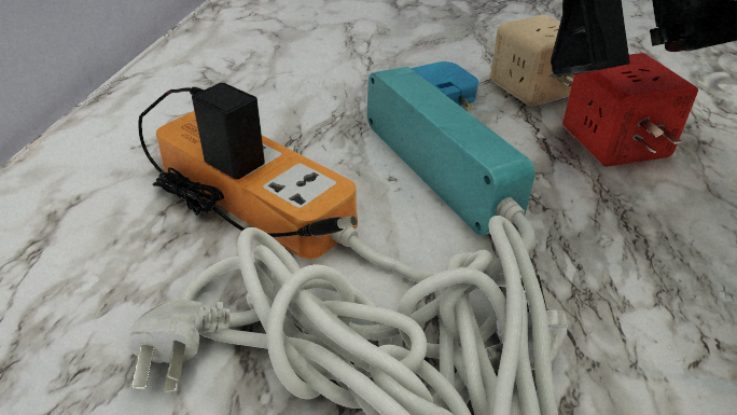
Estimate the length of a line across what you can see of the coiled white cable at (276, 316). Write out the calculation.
Physical span ≈ 13.2 cm
Endpoints: (158, 304), (424, 333)
Apparent span = √((424 - 158)² + (333 - 304)²) = 268 px
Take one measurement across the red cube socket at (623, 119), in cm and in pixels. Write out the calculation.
Physical span ≈ 9.3 cm
Endpoints: (607, 166), (646, 54)
Apparent span = √((646 - 607)² + (166 - 54)²) = 119 px
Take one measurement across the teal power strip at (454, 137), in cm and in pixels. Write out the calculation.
Physical span ≈ 5.9 cm
Endpoints: (418, 174), (475, 117)
Apparent span = √((475 - 418)² + (174 - 117)²) = 81 px
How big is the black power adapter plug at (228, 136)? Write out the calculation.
Physical span ≈ 6.1 cm
Endpoints: (221, 83), (235, 178)
Apparent span = √((235 - 221)² + (178 - 83)²) = 96 px
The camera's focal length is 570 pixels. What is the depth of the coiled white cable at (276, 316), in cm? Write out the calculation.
Distance from the camera = focal length × physical span / apparent span = 570 × 13.2 / 268 = 28.1 cm
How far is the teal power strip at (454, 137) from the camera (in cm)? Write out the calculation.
Distance from the camera = focal length × physical span / apparent span = 570 × 5.9 / 81 = 41.5 cm
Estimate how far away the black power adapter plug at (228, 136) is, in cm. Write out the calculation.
Distance from the camera = focal length × physical span / apparent span = 570 × 6.1 / 96 = 36.2 cm
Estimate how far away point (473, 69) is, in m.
0.553
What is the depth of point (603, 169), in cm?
41.8
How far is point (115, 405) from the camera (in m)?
0.272
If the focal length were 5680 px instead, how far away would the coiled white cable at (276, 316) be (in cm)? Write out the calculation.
Distance from the camera = focal length × physical span / apparent span = 5680 × 13.2 / 268 = 279.8 cm
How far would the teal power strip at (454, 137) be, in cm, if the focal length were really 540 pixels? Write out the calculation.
Distance from the camera = focal length × physical span / apparent span = 540 × 5.9 / 81 = 39.3 cm
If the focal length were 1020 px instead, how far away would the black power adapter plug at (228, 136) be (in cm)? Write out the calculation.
Distance from the camera = focal length × physical span / apparent span = 1020 × 6.1 / 96 = 64.8 cm
